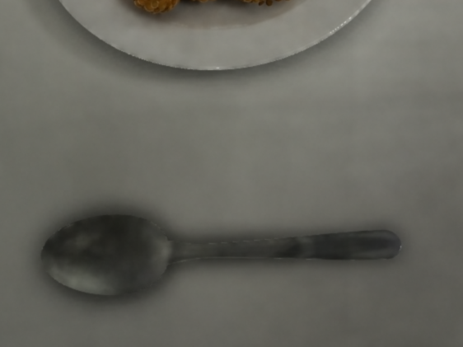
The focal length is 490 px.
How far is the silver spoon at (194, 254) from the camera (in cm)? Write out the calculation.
Actual size ~ 14.7 cm
Edges: (41, 254), (397, 254)
Size in pixels = 397 - 41 = 356 px
Depth = focal length * actual size / size in pixels = 490 * 14.7 / 356 = 20.2 cm
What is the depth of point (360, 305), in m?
0.202
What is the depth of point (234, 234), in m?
0.215
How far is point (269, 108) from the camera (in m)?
0.233
